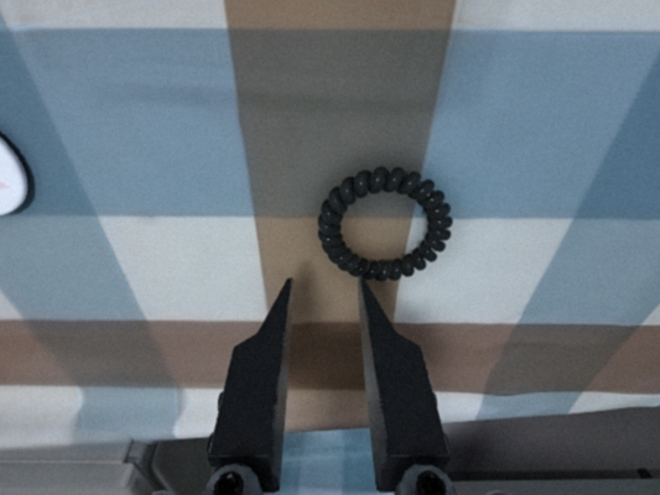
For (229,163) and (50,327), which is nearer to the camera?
(229,163)

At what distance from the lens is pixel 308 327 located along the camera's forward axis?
0.18 meters

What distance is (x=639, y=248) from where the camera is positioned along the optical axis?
0.15 metres

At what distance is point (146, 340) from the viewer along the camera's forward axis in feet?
0.63

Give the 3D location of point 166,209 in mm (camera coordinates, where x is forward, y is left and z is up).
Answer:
(140, 66, 15)

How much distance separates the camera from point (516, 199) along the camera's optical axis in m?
0.14

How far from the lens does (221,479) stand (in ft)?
0.20

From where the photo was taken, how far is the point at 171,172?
0.13 meters

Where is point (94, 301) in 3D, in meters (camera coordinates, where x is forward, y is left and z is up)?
(0.172, 0.117, -0.027)

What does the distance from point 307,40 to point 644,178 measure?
0.13 metres

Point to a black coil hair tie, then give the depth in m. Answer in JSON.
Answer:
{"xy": [373, 181], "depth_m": 0.123}

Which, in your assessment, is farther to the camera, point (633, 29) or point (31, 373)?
point (31, 373)

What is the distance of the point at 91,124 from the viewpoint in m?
0.12

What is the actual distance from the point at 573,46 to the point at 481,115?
30 millimetres

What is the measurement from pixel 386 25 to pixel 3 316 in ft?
0.73

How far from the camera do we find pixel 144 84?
0.11 meters

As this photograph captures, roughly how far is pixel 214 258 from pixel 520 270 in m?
0.14

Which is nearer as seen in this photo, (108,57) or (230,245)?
(108,57)
